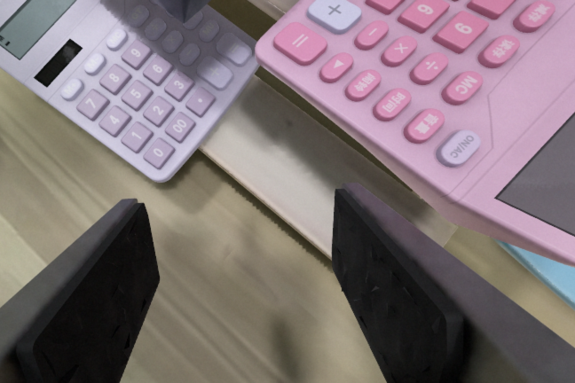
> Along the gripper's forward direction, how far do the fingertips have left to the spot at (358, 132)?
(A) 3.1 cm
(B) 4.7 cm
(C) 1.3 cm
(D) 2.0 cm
(B)
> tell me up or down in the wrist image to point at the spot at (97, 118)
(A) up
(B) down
(A)
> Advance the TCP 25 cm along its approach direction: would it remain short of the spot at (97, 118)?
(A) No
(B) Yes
(A)
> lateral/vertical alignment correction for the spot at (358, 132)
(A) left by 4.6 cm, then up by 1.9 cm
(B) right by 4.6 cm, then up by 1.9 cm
(B)
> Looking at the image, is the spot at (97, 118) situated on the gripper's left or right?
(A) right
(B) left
(B)
